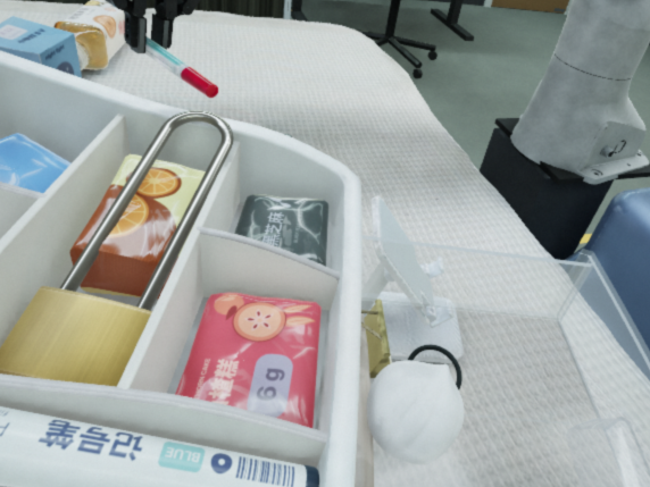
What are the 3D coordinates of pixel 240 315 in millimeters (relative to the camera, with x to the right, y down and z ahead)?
(-26, 22, 170)

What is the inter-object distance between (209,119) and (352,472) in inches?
5.50

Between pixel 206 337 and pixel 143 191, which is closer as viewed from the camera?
pixel 206 337

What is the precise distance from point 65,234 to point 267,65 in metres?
0.682

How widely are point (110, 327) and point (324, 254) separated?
74 millimetres

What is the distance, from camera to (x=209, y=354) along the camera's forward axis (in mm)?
158

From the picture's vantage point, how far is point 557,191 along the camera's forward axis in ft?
2.181

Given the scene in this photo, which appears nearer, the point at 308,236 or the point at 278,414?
the point at 278,414

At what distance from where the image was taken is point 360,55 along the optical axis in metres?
0.887

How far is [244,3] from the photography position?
63.66 inches

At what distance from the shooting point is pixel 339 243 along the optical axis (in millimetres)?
198

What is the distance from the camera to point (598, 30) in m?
0.539

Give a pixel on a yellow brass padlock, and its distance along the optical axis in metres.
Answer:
[68, 344], 0.154 metres

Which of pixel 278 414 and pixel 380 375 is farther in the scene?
pixel 380 375

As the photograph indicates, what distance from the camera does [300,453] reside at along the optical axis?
13.8 cm

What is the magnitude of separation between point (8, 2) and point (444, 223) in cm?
80.9

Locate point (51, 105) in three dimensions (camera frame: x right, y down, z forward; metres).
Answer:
(-0.105, -0.056, 0.208)

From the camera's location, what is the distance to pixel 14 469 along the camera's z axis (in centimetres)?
11.7
